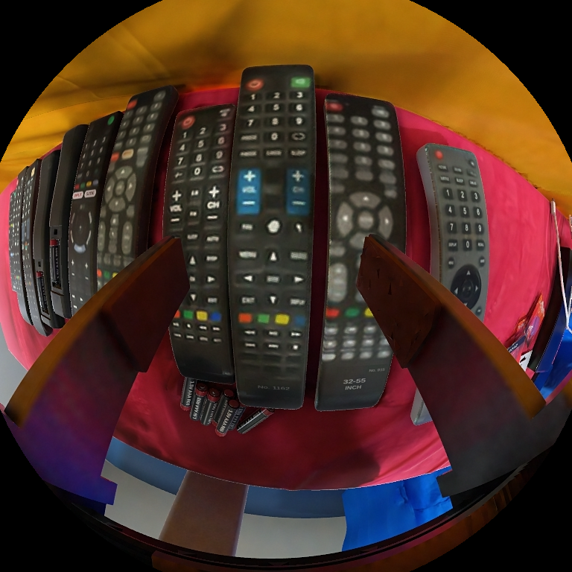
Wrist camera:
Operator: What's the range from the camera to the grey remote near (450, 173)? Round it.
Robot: Somewhere near 9 cm.
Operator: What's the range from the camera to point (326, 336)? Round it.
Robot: Somewhere near 12 cm.
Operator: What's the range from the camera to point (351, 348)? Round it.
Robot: Somewhere near 12 cm.
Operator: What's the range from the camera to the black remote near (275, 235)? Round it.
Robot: Somewhere near 10 cm.
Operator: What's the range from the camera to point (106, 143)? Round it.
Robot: Somewhere near 10 cm.
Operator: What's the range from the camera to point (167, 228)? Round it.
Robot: Somewhere near 11 cm.
